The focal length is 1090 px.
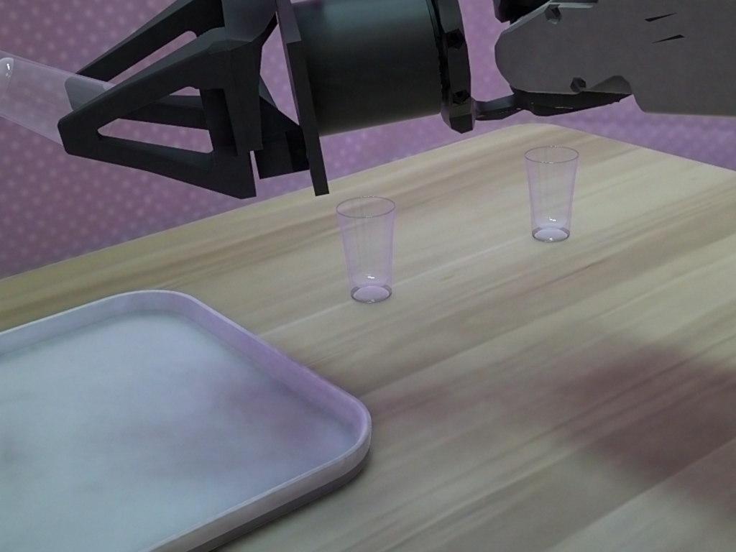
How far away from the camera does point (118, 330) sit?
0.599m

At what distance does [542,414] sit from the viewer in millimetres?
498

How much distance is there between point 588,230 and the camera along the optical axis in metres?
0.697

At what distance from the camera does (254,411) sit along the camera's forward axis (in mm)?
510

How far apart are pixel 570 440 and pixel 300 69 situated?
0.201 metres

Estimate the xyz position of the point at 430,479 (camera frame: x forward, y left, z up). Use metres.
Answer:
(0.457, -0.026, -0.085)

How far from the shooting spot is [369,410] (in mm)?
510

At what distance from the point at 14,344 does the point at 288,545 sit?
9.11 inches

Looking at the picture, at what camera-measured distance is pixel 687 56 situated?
1.291 feet

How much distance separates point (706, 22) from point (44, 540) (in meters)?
0.317

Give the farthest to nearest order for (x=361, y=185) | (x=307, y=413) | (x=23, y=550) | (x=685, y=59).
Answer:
(x=361, y=185), (x=307, y=413), (x=23, y=550), (x=685, y=59)

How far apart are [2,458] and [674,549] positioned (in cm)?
29.0

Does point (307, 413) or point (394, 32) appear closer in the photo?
point (394, 32)

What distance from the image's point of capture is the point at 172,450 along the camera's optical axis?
0.484 m

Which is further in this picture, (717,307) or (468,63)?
(717,307)

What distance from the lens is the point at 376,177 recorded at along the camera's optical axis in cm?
81.8

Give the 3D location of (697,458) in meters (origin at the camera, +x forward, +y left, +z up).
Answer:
(0.458, -0.139, -0.077)
